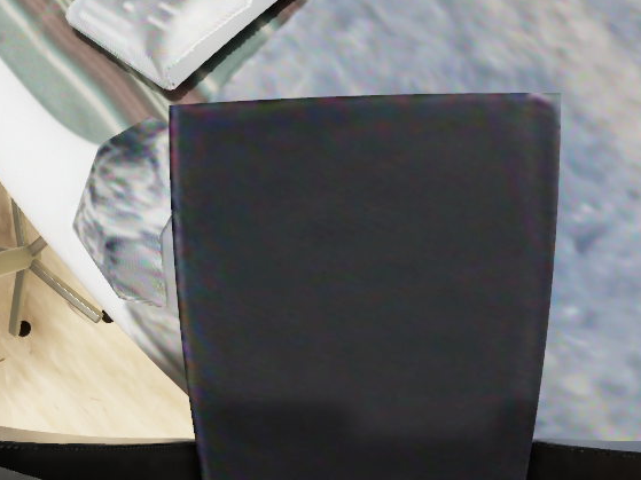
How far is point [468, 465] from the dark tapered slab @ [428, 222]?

about 5.0 centimetres

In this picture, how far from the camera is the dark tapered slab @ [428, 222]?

about 9.0 centimetres

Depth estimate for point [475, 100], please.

about 8.6 centimetres

